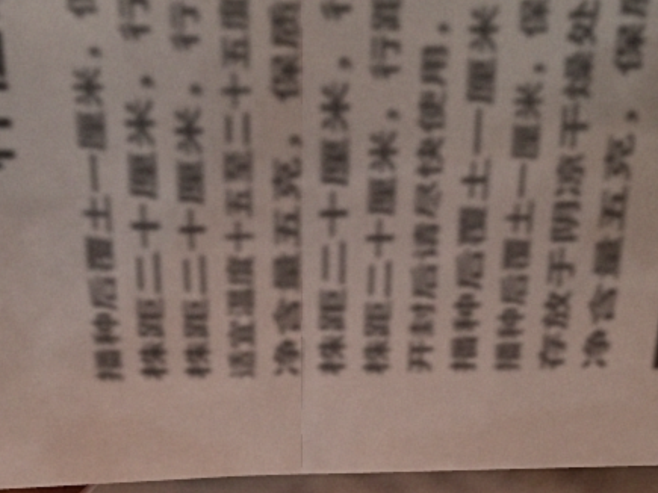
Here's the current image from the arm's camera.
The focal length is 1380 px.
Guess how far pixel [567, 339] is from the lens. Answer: I'd estimate 10.9cm.
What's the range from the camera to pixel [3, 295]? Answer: Close to 10.5cm.
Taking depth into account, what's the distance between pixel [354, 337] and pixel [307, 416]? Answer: Looks like 0.8cm.
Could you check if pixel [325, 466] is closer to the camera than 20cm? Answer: Yes
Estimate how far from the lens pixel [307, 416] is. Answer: Estimated at 11.1cm.
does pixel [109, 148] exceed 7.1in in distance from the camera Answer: No
